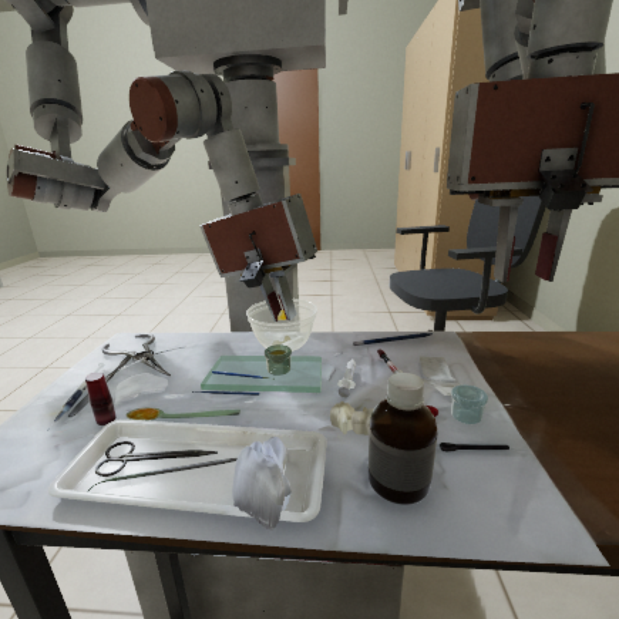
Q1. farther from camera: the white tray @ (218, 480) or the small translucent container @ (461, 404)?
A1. The small translucent container.

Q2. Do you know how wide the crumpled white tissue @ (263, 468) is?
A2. 4.7 cm.

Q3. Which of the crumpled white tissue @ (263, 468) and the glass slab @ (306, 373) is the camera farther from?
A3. The glass slab.

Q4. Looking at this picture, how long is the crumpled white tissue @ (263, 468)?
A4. 7.0 cm.

